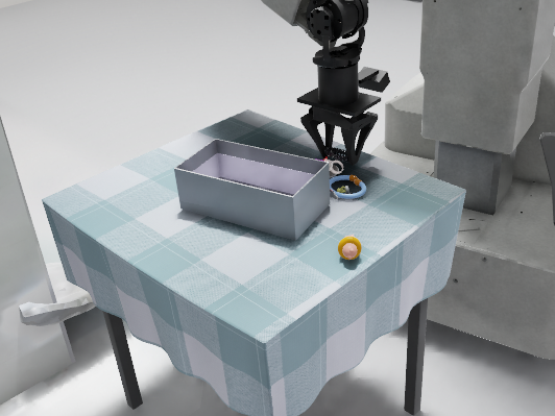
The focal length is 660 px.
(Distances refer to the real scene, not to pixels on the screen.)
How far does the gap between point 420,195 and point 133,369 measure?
59.3 cm

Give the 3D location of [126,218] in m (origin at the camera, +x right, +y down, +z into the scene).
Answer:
(-0.209, 0.014, 0.922)

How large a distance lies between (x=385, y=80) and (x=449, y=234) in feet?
0.817

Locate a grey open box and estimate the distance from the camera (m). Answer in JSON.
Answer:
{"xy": [292, 185], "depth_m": 0.931}

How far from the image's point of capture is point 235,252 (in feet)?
2.736

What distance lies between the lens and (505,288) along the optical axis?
1138 mm

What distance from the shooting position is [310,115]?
977mm

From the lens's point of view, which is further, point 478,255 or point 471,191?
point 471,191

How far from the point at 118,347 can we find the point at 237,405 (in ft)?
1.267

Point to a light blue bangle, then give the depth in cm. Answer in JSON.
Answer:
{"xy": [335, 193], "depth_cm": 92.4}

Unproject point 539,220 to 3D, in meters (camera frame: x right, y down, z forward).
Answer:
(0.474, 0.023, 1.199)

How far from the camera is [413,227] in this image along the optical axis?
85.3cm

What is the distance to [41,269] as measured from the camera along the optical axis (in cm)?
118.3

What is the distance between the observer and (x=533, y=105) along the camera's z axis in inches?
47.01

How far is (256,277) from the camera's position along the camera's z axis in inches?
30.97

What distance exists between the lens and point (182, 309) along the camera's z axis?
79.0 cm

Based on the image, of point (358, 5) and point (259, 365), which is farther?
point (358, 5)

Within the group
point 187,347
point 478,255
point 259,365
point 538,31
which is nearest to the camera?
point 259,365

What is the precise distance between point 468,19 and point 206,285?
2.029 feet
